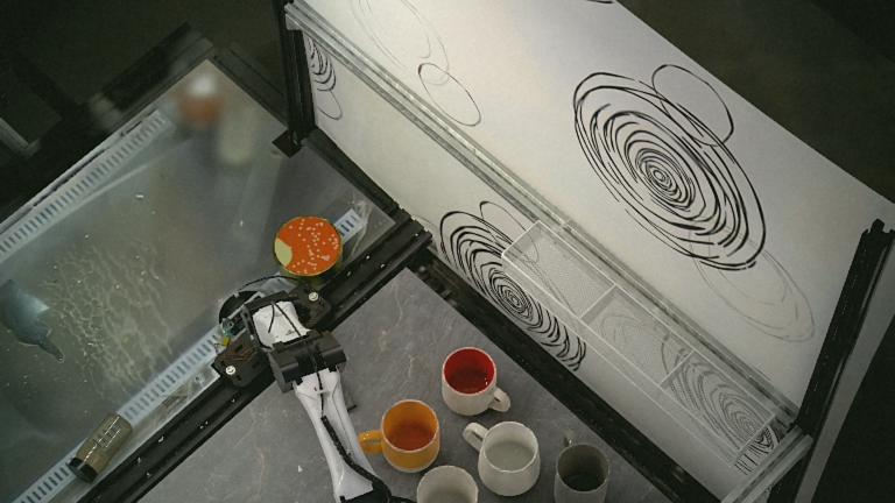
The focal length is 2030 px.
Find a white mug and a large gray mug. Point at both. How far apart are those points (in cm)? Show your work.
White mug: pixel (501, 455), depth ≈ 313.6 cm
Large gray mug: pixel (583, 469), depth ≈ 310.7 cm
Difference across the image ≈ 12.6 cm
Depth difference = 313.6 − 310.7 = 2.9 cm
Distance = √(difference across the image² + depth difference²) = √(12.6² + 2.9²) = 12.9 cm
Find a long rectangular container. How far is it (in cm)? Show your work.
Position in the image: (632, 325)
Opposite edges: (517, 239), (753, 441)
Apparent size = √((753 − 517)² + (441 − 239)²) = 311 px
Physical size ≈ 44.4 cm
Distance = focal length × physical size / apparent size = 2030 × 44.4 / 311 = 289.8 cm
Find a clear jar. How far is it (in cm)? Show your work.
Position in the image: (108, 439)
Opposite edges: (100, 447), (123, 418)
Apparent size = √((123 − 100)² + (447 − 418)²) = 37 px
Physical size ≈ 5.8 cm
Distance = focal length × physical size / apparent size = 2030 × 5.8 / 37 = 318.2 cm
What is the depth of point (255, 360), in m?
3.20
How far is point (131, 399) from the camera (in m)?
3.19
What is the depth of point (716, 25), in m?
2.61
